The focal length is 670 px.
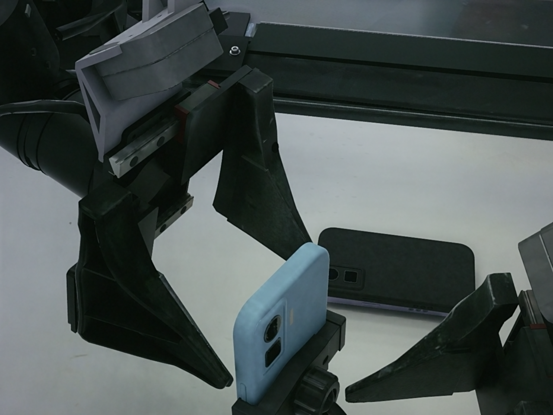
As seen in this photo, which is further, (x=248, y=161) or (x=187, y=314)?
(x=248, y=161)

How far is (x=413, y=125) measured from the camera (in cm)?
80.5

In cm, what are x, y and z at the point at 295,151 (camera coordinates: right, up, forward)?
(2.2, 6.5, 76.9)

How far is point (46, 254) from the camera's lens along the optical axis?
2.239 ft

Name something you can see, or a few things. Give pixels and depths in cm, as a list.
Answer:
- light blue phone (260, 347): 33.1 cm

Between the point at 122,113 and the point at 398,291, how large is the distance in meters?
0.383

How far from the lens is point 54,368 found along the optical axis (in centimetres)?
60.2

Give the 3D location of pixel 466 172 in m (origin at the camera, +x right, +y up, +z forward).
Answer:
(0.212, 0.039, 0.744)

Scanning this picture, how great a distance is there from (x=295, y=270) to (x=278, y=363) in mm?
56

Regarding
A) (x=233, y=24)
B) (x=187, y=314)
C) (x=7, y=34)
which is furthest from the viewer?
(x=233, y=24)

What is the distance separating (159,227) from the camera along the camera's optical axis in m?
0.388

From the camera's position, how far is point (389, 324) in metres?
0.624

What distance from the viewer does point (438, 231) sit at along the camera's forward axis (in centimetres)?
69.2

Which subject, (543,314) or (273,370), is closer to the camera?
(543,314)

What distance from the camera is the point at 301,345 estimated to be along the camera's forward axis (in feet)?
1.252

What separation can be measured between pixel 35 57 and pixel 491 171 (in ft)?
1.814

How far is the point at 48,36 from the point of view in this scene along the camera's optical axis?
0.334m

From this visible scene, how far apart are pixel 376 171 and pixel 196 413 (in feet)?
1.088
